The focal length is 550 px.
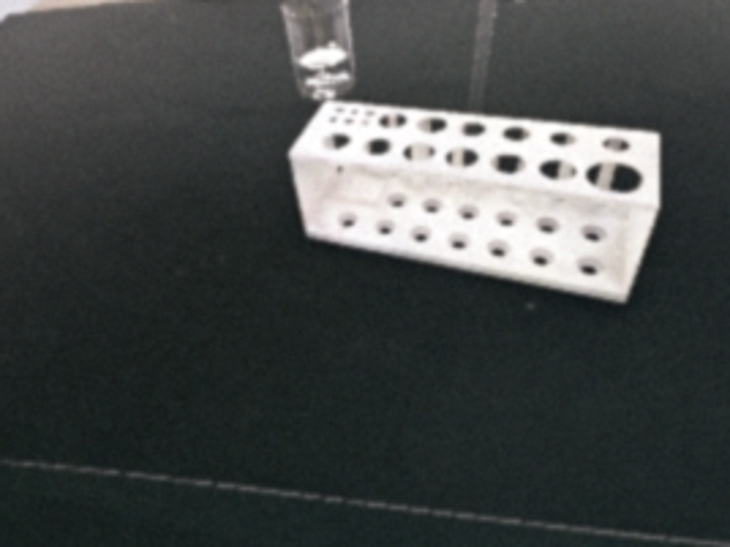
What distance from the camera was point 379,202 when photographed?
0.456m

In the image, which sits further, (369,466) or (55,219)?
(55,219)

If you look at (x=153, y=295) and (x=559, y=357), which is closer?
(x=559, y=357)

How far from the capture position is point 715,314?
379 millimetres

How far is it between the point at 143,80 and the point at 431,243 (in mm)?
471

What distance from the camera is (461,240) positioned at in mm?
429

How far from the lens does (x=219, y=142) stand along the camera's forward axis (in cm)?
55.0

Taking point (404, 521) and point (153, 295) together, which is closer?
point (404, 521)

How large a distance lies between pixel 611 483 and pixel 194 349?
25.8 cm

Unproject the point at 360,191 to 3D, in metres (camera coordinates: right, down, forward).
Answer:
(-0.008, -0.071, 0.455)

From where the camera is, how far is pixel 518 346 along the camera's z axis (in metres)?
0.371

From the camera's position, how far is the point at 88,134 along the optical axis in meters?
0.583

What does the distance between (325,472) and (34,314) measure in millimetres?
266

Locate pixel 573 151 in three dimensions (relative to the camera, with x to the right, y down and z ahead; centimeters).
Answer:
(12.6, -8.0, 35.9)

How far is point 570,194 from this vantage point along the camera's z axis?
0.334m

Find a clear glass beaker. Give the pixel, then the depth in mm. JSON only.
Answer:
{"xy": [328, 36], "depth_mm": 531}

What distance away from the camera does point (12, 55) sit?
75.6 centimetres

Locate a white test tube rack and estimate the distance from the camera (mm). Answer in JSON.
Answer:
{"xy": [379, 183], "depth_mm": 460}

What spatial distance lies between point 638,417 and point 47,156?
0.586 metres
